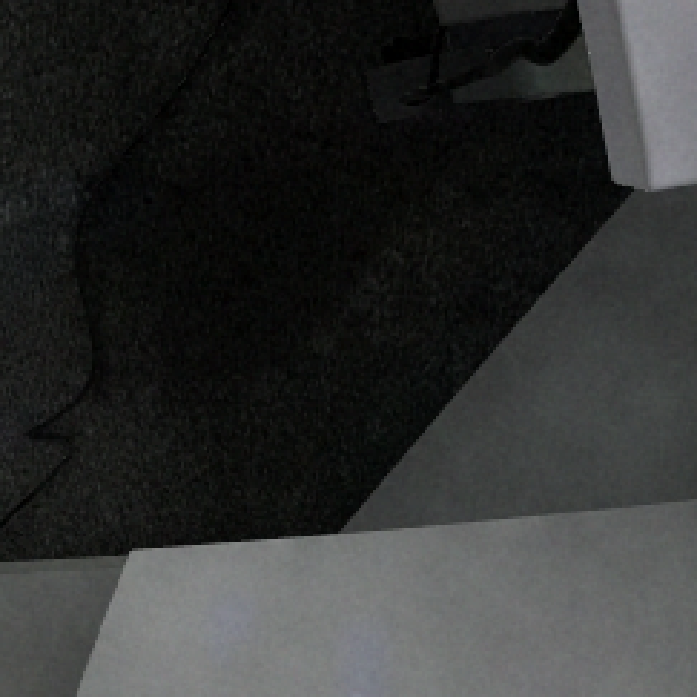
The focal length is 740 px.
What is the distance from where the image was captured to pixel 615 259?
65.9 cm

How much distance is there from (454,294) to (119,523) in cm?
54.3

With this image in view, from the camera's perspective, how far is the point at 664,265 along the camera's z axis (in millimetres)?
572

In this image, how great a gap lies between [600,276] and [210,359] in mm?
478

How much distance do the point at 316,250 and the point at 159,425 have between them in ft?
0.98

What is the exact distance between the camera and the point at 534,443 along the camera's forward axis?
574 mm

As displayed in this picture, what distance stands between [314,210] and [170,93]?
22.0cm

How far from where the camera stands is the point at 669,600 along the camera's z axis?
17.0 cm

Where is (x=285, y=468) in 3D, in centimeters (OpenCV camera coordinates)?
(-8.3, 15.4, 95.3)

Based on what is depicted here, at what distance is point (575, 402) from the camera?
1.832ft

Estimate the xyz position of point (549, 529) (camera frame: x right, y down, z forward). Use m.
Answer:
(0.059, 0.053, 0.210)

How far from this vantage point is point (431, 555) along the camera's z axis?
0.666 feet

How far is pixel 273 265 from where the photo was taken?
87.6cm

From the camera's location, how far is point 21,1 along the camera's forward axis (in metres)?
0.78

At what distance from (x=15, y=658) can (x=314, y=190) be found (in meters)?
0.61

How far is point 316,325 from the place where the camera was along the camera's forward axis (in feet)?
2.95

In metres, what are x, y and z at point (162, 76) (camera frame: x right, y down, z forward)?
(-0.220, -0.315, 0.809)
